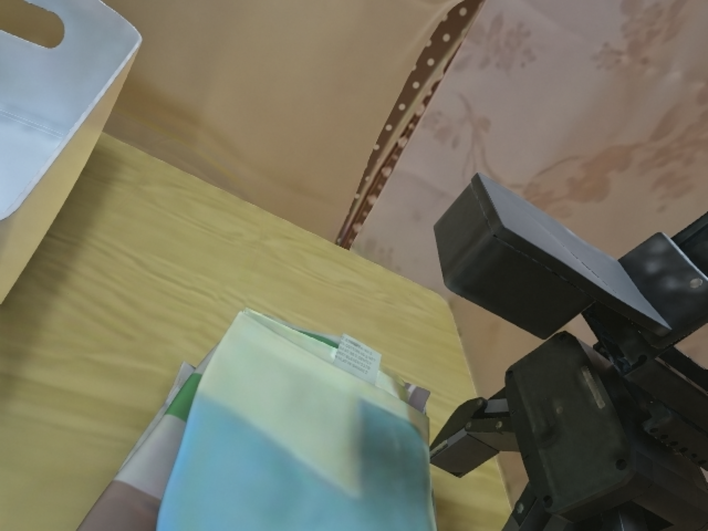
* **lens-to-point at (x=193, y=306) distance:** 0.319 metres.
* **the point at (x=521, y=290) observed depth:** 0.137 metres.
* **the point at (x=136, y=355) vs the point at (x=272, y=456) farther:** The point at (x=136, y=355).
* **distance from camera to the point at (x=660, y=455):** 0.171 metres.
